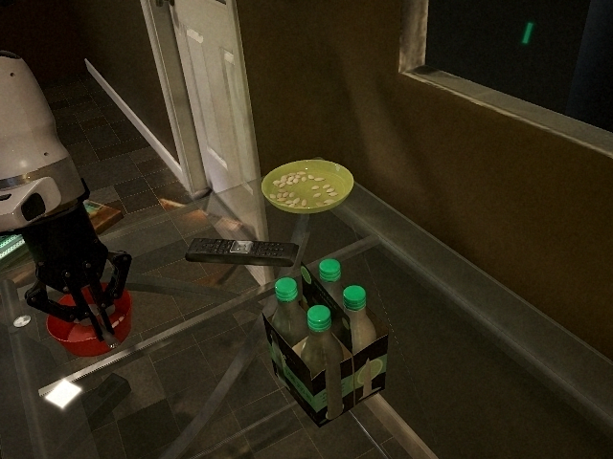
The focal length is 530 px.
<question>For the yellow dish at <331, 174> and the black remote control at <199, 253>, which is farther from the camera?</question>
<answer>The yellow dish</answer>
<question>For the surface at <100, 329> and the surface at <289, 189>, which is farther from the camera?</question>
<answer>The surface at <289, 189></answer>
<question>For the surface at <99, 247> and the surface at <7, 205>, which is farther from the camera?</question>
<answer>The surface at <99, 247></answer>
